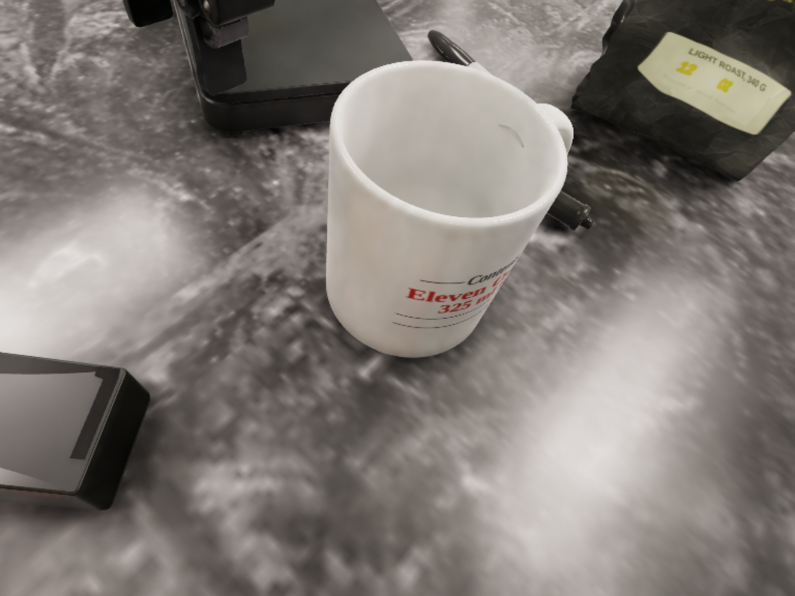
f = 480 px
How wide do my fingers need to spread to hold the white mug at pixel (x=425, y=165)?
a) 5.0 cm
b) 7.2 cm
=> b
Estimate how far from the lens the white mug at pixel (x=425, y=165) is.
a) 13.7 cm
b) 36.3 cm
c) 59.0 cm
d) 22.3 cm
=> d
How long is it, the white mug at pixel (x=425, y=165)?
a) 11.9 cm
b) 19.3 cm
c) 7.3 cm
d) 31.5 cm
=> a
